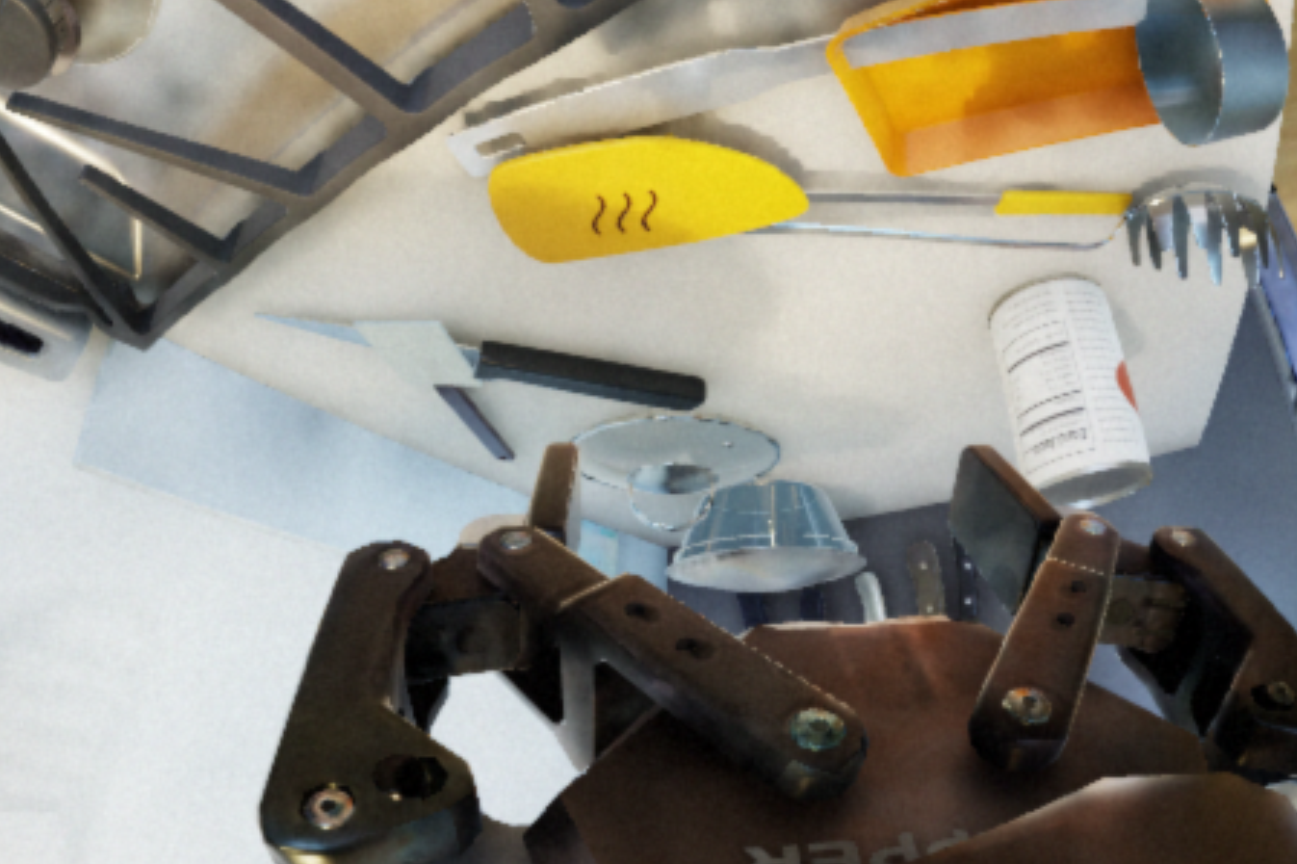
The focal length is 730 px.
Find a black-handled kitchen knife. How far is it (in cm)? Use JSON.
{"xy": [625, 388], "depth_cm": 44.8}
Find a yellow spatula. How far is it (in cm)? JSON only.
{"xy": [680, 203], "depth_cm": 28.1}
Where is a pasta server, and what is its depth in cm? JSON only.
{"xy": [1191, 197], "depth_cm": 24.6}
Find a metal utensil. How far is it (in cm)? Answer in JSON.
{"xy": [1234, 41], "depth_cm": 14.4}
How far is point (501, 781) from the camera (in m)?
0.61
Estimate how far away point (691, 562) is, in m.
0.63
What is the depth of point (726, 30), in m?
0.23
